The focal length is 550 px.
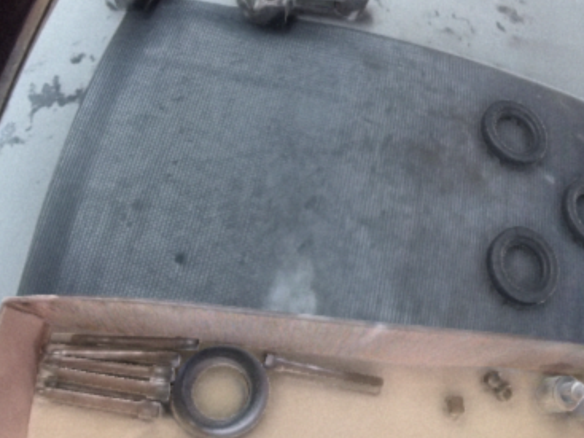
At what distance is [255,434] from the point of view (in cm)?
24.0

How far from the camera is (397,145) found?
0.308m

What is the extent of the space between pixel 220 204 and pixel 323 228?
0.055 m

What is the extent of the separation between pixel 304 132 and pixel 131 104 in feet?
0.327

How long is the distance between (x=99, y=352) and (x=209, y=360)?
0.171 feet

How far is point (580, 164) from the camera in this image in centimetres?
32.2

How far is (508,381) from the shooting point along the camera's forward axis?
0.262m

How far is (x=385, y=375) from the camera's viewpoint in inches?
10.11

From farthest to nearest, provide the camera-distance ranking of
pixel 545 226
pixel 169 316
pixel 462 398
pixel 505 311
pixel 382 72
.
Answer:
1. pixel 382 72
2. pixel 545 226
3. pixel 505 311
4. pixel 462 398
5. pixel 169 316

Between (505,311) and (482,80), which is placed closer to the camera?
(505,311)

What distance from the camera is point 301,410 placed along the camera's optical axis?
246 mm

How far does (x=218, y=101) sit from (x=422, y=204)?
0.418 ft

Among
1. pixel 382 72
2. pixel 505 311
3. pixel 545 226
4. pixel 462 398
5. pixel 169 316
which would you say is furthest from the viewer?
pixel 382 72

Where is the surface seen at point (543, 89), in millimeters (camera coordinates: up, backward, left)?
(91, -341, -169)

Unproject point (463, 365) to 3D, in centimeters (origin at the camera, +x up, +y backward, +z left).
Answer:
(-7.2, -26.3, -8.8)

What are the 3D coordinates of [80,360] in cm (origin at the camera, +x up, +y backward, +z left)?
(-6.5, -23.7, 9.9)

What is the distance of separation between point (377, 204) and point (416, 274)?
43mm

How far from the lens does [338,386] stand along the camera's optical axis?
252mm

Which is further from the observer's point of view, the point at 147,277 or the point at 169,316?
the point at 147,277

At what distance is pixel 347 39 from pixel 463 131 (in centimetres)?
9.2

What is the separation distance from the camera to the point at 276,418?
0.800ft

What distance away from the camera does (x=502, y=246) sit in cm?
28.2

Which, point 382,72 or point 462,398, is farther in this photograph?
point 382,72
